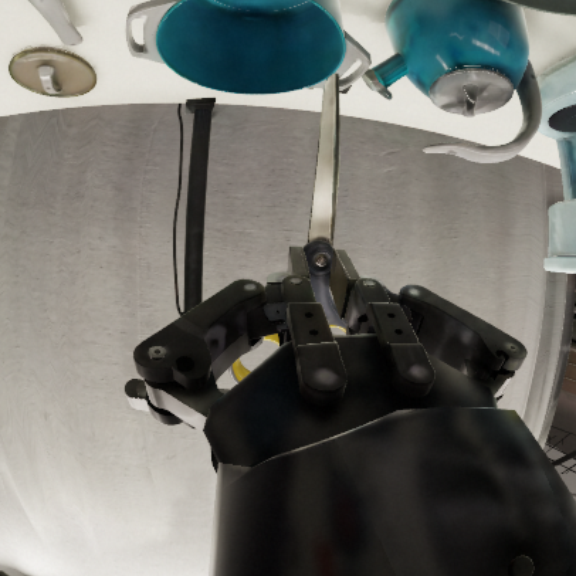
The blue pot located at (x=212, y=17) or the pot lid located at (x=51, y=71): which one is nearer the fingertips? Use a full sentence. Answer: When the blue pot located at (x=212, y=17) and the pot lid located at (x=51, y=71) are compared by distance to the fingertips, the closer is the blue pot.
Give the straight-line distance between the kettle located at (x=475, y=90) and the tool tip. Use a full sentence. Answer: The distance separating the kettle located at (x=475, y=90) from the fingertips is 16.5 cm.
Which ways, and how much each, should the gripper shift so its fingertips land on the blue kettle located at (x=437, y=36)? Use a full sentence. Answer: My fingers reach the blue kettle located at (x=437, y=36) once I move 8.6 cm to the right, 14.3 cm up and 4.4 cm forward.
